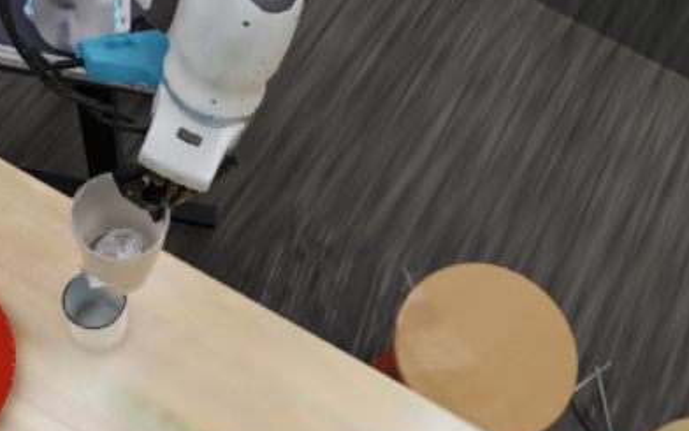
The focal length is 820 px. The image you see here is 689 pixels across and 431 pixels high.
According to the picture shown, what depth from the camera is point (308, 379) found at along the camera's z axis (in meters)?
1.052

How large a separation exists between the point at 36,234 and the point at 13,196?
0.218ft

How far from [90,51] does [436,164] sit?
181.9 cm

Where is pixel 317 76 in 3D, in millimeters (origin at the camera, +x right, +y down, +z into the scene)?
(-86, -422, 2534)

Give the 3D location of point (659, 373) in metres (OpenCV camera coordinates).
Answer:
(0.856, 0.432, 2.277)

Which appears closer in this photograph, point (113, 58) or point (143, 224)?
point (113, 58)

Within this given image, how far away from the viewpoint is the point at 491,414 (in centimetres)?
141.2

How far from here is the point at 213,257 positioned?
86.59 inches

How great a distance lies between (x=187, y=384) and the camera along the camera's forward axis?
3.341 ft

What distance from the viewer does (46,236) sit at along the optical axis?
1070 mm

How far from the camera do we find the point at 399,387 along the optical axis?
1.071 meters

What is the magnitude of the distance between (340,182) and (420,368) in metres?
1.026

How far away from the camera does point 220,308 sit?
1.072 meters

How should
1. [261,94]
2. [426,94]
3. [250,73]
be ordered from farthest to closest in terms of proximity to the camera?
[426,94] → [261,94] → [250,73]

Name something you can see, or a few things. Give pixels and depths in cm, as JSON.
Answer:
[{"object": "tall white cup", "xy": [118, 255], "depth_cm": 89.1}]

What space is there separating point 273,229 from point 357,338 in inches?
15.04

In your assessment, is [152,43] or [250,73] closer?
[250,73]

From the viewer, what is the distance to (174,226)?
7.289 ft
